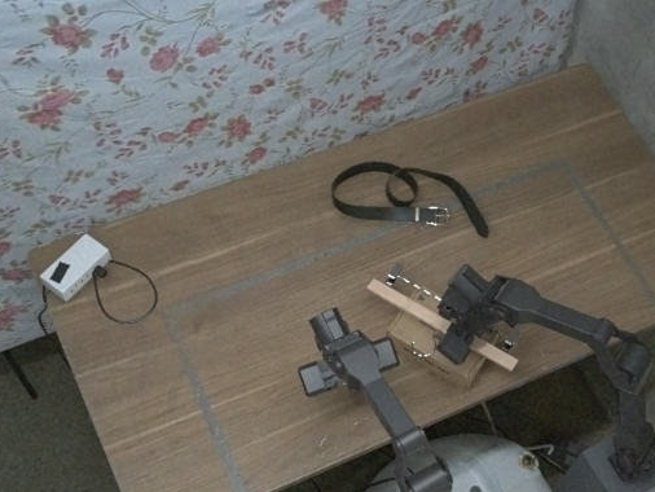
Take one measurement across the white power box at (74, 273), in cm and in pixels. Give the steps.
True size ≈ 14.5 cm
Edges: (54, 293), (104, 246)
Size in the image = sqrt((104 - 54)^2 + (293 - 246)^2) = 69 px
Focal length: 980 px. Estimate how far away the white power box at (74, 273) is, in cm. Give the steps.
Depth = focal length * true size / size in the image = 980 * 14.5 / 69 = 205.9 cm
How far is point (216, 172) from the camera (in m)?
2.25
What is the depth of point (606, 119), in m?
2.49
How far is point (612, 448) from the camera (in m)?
2.11
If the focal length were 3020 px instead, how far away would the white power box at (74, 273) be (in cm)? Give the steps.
Depth = focal length * true size / size in the image = 3020 * 14.5 / 69 = 634.6 cm
